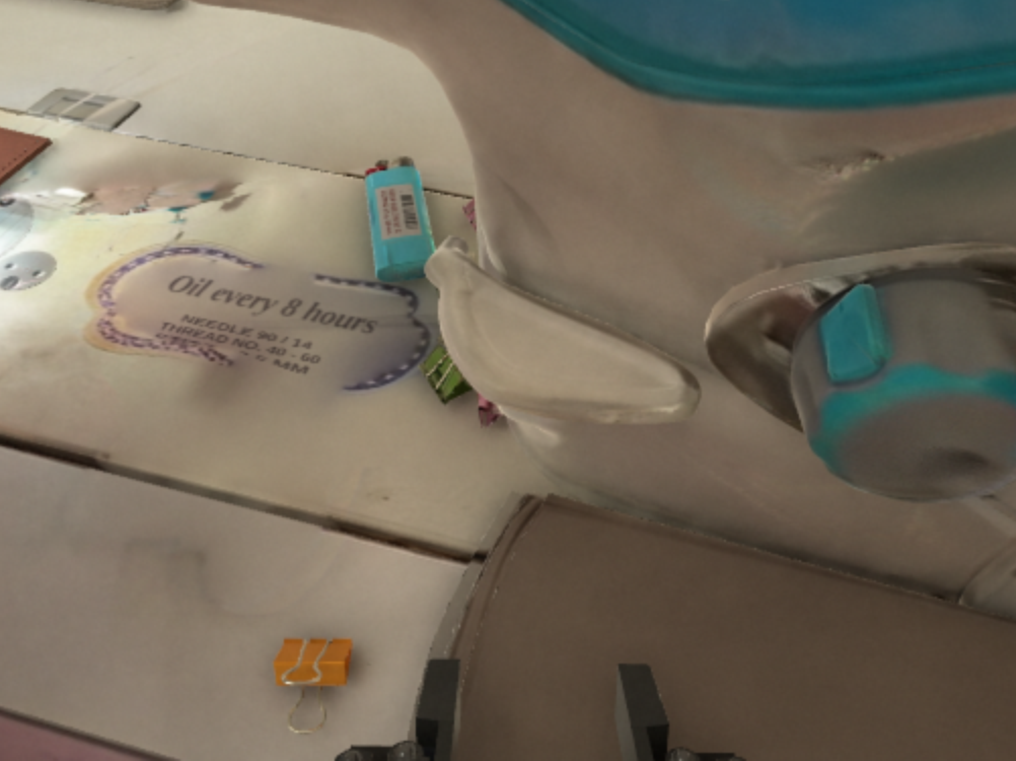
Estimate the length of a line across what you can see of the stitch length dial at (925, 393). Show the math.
Actual size ~ 4.6 cm
Edge pixels: (925, 265), (925, 503)
Apparent size = 503 - 265 = 238 px
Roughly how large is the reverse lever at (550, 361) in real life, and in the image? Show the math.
Actual size ~ 5.6 cm
Edge pixels: (440, 299), (656, 421)
Apparent size = sqrt((656 - 440)**2 + (421 - 299)**2) = 248 px
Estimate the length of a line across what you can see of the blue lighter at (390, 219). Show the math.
Actual size ~ 2.6 cm
Edge pixels: (369, 223), (427, 215)
Apparent size = sqrt((427 - 369)**2 + (223 - 215)**2) = 59 px
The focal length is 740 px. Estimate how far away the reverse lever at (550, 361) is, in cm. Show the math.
Depth = focal length * actual size / apparent size = 740 * 5.6 / 248 = 16.7 cm
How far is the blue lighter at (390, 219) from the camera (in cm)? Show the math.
Depth = focal length * actual size / apparent size = 740 * 2.6 / 59 = 32.6 cm
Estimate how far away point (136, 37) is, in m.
0.45
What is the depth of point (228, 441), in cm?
25.5
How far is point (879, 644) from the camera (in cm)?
21.1
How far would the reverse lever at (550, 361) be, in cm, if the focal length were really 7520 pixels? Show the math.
Depth = focal length * actual size / apparent size = 7520 * 5.6 / 248 = 169.8 cm
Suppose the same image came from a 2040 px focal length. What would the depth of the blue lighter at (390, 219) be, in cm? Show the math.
Depth = focal length * actual size / apparent size = 2040 * 2.6 / 59 = 89.9 cm
